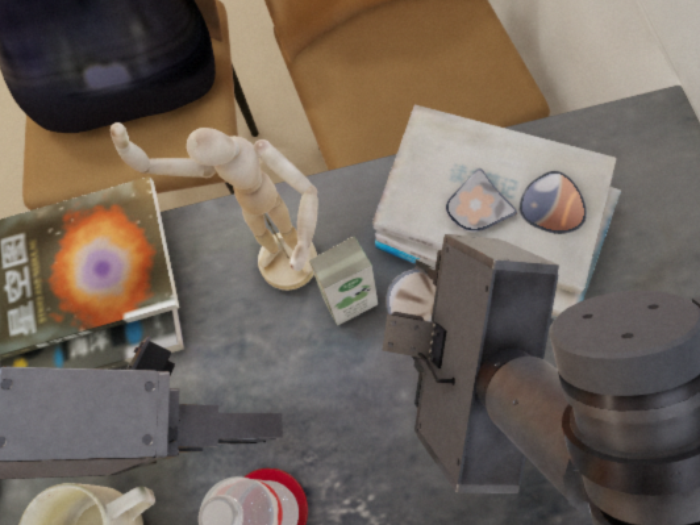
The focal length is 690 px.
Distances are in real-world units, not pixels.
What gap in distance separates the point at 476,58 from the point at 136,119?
2.043ft

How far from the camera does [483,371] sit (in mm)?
423

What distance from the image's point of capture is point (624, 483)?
266 mm

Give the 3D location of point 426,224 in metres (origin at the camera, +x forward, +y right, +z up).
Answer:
(0.747, 0.083, 0.042)

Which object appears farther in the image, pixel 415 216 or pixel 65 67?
pixel 65 67

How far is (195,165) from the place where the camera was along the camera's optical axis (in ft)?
1.89

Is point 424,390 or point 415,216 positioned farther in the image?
point 415,216

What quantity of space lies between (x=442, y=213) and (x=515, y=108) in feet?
1.68

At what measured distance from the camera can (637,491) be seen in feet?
0.87

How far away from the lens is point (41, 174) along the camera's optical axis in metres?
1.21

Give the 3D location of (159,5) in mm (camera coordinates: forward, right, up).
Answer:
(1065, -302, 407)

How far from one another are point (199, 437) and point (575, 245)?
18.27 inches

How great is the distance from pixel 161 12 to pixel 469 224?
0.65 m

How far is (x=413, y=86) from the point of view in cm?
120.8

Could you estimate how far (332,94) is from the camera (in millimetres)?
1216

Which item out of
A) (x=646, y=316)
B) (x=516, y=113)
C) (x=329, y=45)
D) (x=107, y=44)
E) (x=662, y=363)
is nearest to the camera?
(x=662, y=363)

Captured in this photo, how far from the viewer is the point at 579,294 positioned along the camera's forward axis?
2.400ft

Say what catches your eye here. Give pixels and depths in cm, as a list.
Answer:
- grey orange flower disc [486,199]: 74.1 cm
